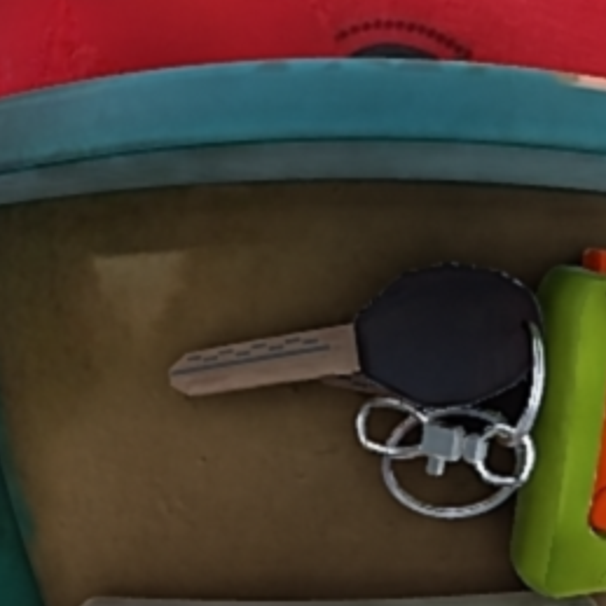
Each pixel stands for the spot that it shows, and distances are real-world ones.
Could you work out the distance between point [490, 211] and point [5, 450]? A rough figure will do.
12 cm
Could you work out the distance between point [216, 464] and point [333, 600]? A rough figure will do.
5 cm
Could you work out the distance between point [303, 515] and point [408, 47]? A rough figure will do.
10 cm
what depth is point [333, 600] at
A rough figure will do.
13 cm
